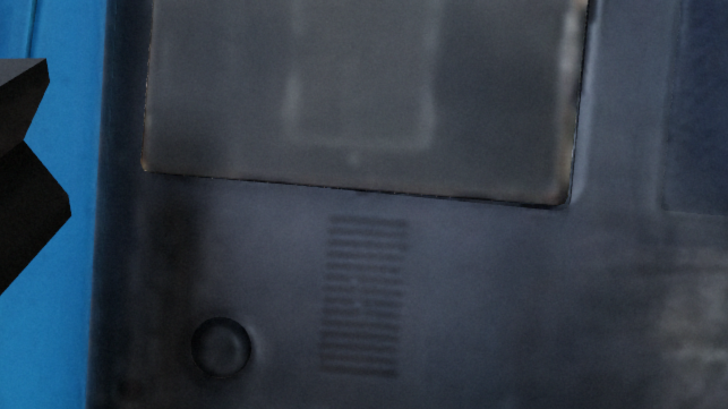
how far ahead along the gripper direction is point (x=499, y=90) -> 45 mm
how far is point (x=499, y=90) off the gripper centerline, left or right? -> 15 mm to the right
